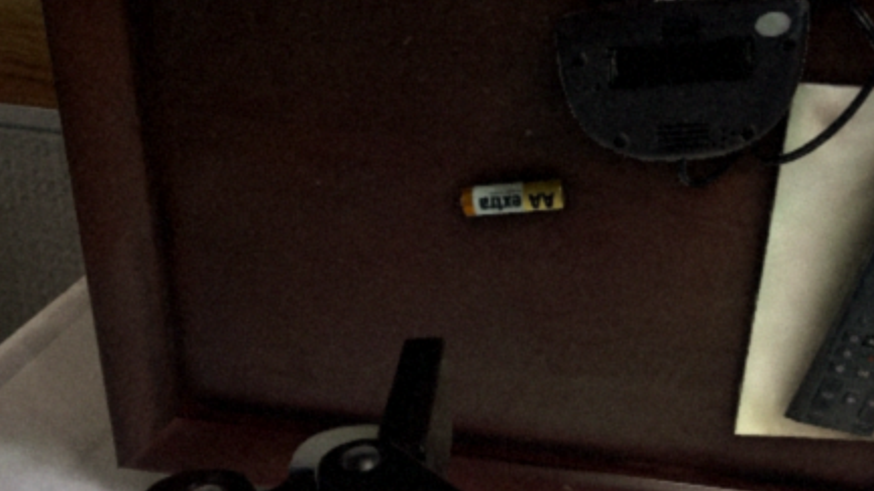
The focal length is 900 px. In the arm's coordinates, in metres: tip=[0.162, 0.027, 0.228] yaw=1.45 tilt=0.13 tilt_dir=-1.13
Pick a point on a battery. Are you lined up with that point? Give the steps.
Battery: at (550, 190)
Where the gripper would land: (644, 62)
Offset right in the picture ≈ -0.043 m
Offset up in the picture ≈ -0.063 m
Picture right, in the arm's axes = (cos(yaw), sin(yaw)) = (cos(1.45), sin(1.45)) = (0.121, 0.993)
Picture up, in the arm's axes = (-sin(yaw), cos(yaw)) = (-0.993, 0.121)
Move = offset right · picture right + offset up · picture up = -0.043 · (0.121, 0.993) + (-0.063) · (-0.993, 0.121) = (0.057, -0.050) m
Target = tip + move = (0.162, 0.027) + (0.057, -0.050) = (0.219, -0.023) m
Length of the move = √(0.057² + (-0.050)²) = 0.076 m
Lined up (within 0.02 m)? 0.076 ≥ 0.02, so no
